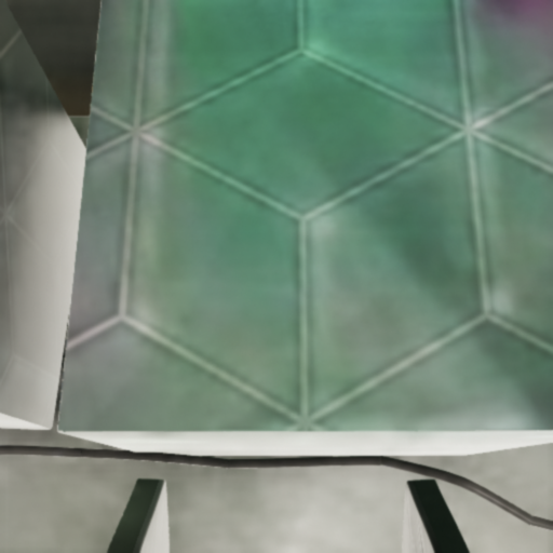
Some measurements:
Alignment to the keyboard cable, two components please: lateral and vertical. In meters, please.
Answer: right: 0.067, down: 0.013
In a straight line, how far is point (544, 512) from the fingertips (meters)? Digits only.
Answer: 0.113
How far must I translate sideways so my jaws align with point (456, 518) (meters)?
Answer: right: 0.060
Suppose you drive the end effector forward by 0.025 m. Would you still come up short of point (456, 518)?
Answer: yes
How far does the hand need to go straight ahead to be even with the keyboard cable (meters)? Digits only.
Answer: 0.016
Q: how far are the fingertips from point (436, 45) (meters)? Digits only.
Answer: 0.118
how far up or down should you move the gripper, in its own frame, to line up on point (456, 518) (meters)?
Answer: down: 0.039
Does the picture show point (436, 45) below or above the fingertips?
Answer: above
